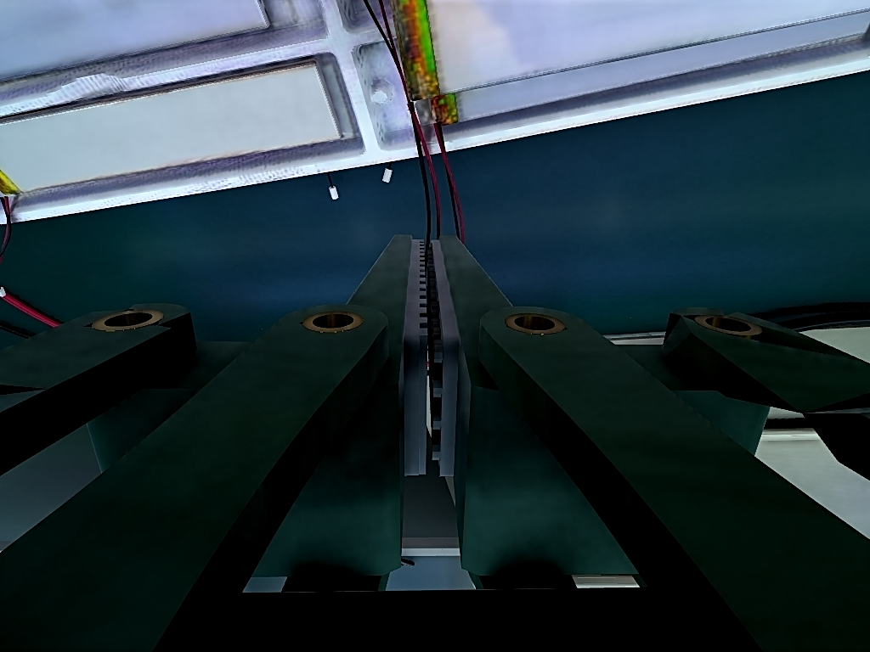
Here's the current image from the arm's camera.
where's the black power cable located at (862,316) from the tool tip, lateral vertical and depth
21.8 cm to the right, then 4.5 cm down, then 8.9 cm forward

